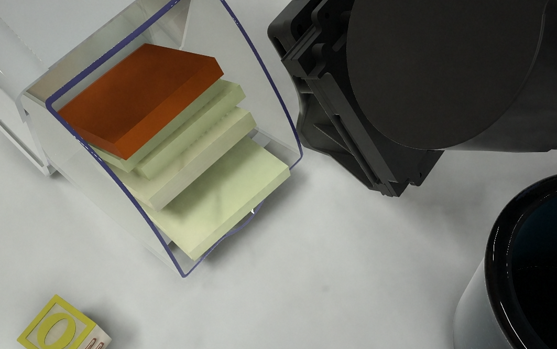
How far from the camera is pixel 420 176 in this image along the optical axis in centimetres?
29.3

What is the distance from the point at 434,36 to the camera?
15.0cm

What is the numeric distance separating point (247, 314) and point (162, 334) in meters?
0.047

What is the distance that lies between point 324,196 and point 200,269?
0.086m

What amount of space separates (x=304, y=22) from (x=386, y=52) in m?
0.097

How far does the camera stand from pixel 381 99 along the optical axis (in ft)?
0.534

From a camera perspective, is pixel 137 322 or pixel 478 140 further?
pixel 137 322

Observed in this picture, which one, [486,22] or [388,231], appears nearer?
[486,22]

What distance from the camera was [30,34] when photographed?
0.874 feet

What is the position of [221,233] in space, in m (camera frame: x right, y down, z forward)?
(-0.032, 0.033, 0.345)

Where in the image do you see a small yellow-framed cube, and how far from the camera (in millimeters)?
(53, 329), 308 millimeters

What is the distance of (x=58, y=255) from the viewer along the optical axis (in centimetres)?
36.1

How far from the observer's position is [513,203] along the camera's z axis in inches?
10.27

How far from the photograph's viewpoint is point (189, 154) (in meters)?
0.339

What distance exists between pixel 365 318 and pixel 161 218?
0.126 meters

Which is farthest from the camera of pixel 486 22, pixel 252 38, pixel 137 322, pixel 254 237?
pixel 252 38

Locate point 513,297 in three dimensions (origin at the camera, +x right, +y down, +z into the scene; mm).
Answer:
(90, 47, 239)

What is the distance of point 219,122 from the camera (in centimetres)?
35.2

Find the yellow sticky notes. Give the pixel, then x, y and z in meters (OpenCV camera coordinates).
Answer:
[167, 189], at (-0.060, 0.008, 0.329)
